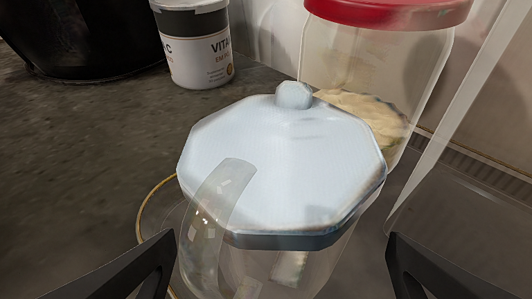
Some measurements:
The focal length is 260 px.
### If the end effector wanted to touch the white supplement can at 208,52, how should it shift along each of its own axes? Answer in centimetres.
8.7 centimeters to the left; 5.7 centimeters up; 26.2 centimeters forward.

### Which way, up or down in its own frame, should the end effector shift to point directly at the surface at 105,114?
Down.

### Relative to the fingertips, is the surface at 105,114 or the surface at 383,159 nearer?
The surface at 383,159.

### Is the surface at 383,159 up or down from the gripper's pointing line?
Up.

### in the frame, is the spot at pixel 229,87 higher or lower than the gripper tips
Higher.

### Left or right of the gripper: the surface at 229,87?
Left.

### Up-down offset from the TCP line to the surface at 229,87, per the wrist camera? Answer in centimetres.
0.9 centimeters up.

